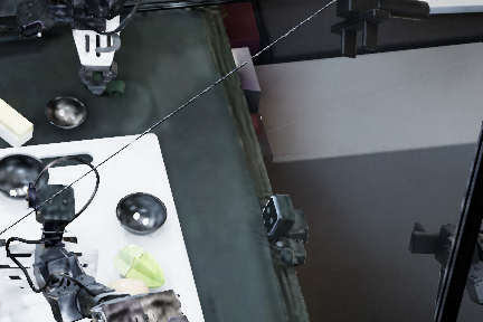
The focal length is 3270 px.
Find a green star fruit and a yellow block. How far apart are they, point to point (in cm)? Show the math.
Green star fruit: pixel (149, 267), depth ≈ 443.4 cm
Yellow block: pixel (15, 131), depth ≈ 458.6 cm
Gap in the image plane ≈ 26.5 cm
Depth gap = 458.6 - 443.4 = 15.2 cm
Straight-line distance = √(gap in the image plane² + depth gap²) = √(26.5² + 15.2²) = 30.5 cm
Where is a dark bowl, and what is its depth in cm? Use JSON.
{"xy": [144, 220], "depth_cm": 452.7}
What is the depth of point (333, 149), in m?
4.973
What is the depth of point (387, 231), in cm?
514.5
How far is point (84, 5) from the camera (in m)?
4.525
